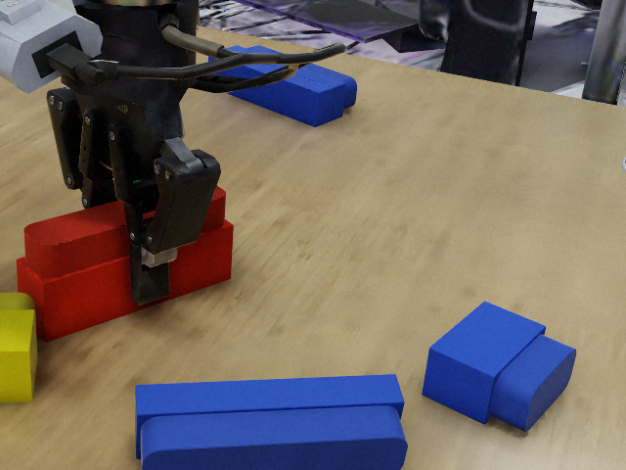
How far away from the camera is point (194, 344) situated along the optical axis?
58.1cm

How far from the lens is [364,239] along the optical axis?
70.8cm

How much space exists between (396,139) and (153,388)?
43.6cm

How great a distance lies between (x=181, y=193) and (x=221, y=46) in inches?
3.25

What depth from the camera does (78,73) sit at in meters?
0.419

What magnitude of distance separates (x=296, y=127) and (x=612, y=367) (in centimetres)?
37.4

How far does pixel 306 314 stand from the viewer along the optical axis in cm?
61.8

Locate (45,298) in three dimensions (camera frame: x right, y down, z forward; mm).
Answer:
(-144, 34, 557)

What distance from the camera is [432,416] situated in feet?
1.775

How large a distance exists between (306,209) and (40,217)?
0.184m

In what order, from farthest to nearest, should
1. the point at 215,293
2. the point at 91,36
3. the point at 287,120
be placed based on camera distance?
1. the point at 287,120
2. the point at 215,293
3. the point at 91,36

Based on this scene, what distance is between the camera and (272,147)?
833mm

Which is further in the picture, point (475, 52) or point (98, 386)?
point (475, 52)

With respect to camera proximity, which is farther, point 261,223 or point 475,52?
point 475,52

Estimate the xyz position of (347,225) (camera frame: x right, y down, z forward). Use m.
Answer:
(0.024, -0.006, 0.724)

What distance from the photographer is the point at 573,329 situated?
628mm

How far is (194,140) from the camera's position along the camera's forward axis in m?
0.832
